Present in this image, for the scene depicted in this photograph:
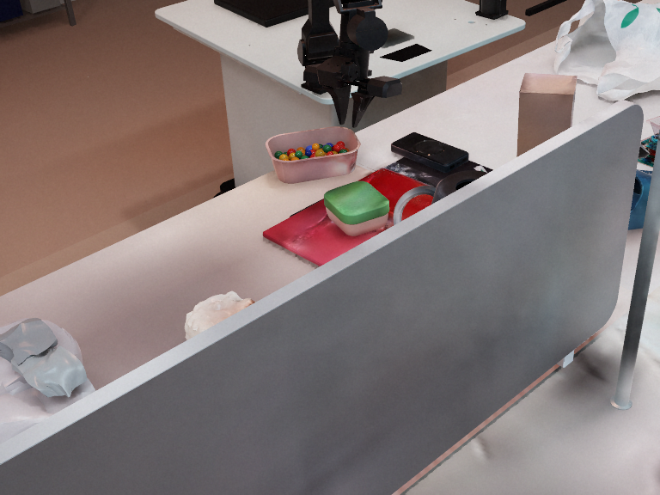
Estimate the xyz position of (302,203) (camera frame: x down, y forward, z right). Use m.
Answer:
(-0.078, 1.507, -0.049)

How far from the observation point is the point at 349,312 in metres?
0.758

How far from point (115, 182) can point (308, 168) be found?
71.39 inches

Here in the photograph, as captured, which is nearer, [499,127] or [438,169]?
[438,169]

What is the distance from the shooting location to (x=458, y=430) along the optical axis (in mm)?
978

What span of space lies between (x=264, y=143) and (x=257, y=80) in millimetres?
197

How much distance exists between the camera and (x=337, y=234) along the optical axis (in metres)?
1.392

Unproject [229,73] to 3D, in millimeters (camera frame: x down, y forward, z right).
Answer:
(-507, 2478, -294)

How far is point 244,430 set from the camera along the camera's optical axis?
0.721 m

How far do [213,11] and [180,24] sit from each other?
4.79 inches

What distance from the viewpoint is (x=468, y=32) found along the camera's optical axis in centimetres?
218.1

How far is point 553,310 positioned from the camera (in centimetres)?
102.6

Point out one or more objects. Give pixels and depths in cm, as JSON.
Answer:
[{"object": "power bank", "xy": [432, 148], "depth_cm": 160.3}, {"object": "green rounded block", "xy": [359, 217], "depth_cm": 135.5}]

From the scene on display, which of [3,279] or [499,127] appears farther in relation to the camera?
[3,279]

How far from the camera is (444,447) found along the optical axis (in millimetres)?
971

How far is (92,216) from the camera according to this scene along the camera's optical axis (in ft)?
9.809

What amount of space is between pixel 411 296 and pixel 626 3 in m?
1.269

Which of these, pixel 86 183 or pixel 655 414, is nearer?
pixel 655 414
